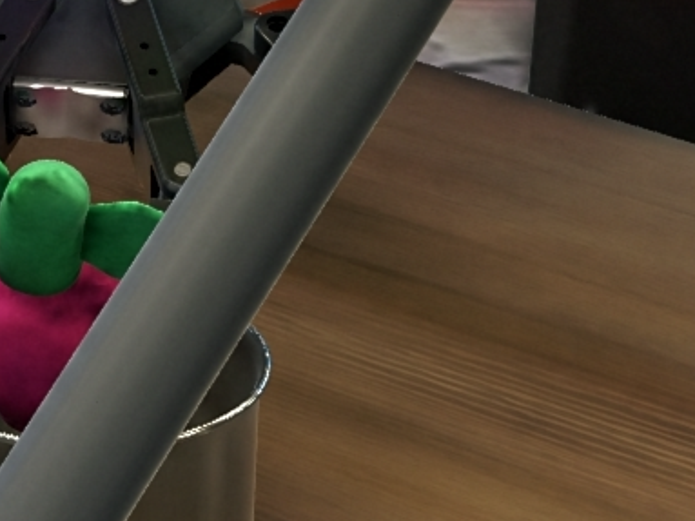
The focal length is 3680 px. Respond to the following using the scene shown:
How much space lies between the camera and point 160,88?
3.100 feet

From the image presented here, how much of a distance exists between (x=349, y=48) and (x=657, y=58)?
2239 mm

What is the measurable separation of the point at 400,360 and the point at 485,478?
72 mm

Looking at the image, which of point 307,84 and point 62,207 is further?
point 62,207

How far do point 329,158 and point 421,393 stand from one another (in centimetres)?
66.1

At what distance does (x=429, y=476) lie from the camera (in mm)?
1031

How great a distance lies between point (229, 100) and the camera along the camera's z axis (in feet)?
4.115

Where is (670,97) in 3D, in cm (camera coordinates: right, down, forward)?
(23.2, -11.7, 265.0)

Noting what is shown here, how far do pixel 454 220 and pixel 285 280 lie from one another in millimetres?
72

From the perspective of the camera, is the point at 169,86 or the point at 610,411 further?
the point at 610,411

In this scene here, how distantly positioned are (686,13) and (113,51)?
5.541ft

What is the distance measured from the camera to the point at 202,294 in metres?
0.406

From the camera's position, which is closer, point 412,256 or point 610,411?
point 610,411

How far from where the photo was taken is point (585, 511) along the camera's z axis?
101.8 cm

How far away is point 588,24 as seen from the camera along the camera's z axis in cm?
265.8

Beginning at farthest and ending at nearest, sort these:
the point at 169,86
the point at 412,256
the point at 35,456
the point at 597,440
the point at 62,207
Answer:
1. the point at 412,256
2. the point at 597,440
3. the point at 169,86
4. the point at 62,207
5. the point at 35,456

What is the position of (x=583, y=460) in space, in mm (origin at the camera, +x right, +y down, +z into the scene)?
(67, 57, 1044)

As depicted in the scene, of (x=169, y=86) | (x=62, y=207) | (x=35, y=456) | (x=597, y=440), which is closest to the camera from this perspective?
(x=35, y=456)

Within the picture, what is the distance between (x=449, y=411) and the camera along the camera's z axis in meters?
1.065

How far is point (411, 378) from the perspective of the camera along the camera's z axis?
3.550 feet

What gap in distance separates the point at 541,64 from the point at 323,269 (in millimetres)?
1560

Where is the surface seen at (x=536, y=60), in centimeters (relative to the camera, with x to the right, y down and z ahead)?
(13.8, -14.6, 269.2)

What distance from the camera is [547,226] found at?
1.180 metres
